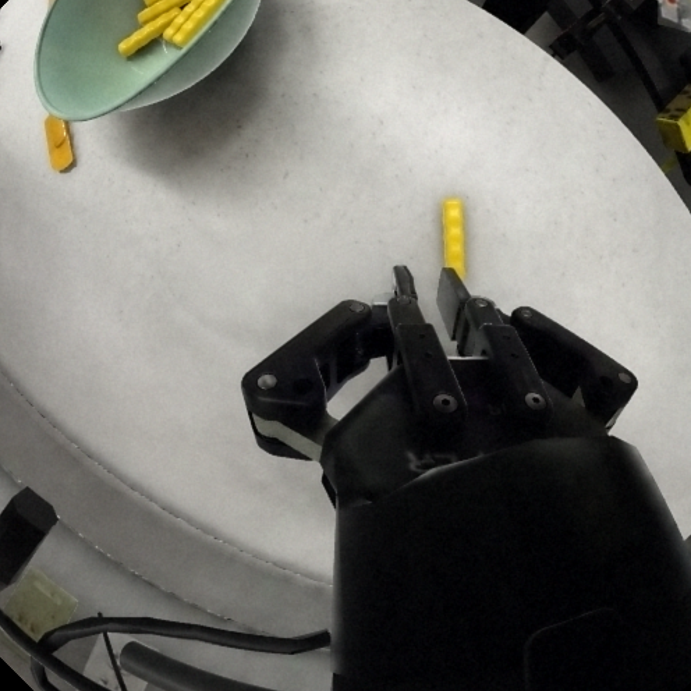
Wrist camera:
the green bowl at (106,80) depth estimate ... 135 mm
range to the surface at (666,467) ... 262 mm
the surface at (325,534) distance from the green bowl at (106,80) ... 467 mm
